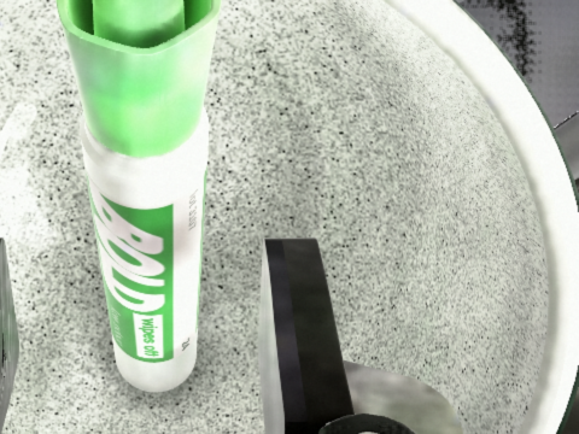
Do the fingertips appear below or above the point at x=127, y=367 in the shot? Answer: above
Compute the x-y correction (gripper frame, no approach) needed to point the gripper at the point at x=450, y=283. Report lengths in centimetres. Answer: right: 5.4 cm and down: 1.7 cm
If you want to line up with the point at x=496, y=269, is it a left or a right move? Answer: right
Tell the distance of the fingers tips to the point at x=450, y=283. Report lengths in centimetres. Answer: 6.2 cm
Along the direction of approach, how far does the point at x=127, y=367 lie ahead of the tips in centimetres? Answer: 3.9 cm
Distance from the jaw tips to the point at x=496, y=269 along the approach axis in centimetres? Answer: 0.9 cm
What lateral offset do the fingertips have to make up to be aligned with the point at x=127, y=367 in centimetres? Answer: left: 0.6 cm
